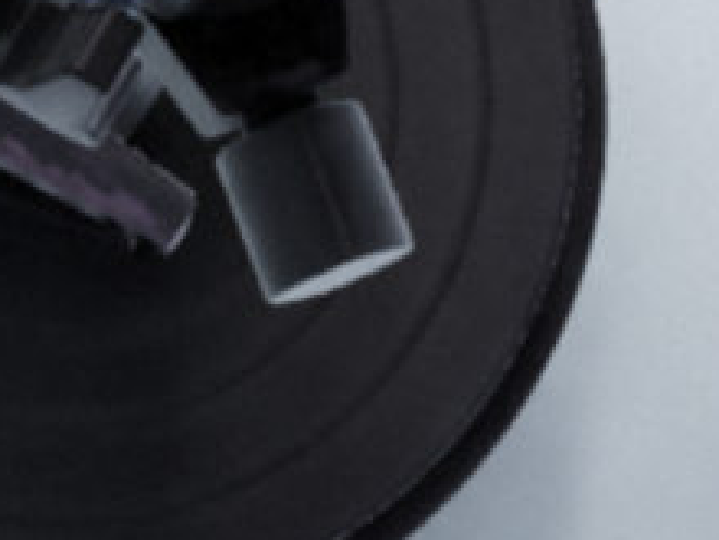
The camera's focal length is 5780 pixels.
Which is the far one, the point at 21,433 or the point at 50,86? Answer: The point at 21,433
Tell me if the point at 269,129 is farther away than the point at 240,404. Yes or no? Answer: No
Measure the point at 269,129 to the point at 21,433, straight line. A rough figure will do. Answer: 14 cm
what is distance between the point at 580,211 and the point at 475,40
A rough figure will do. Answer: 2 cm
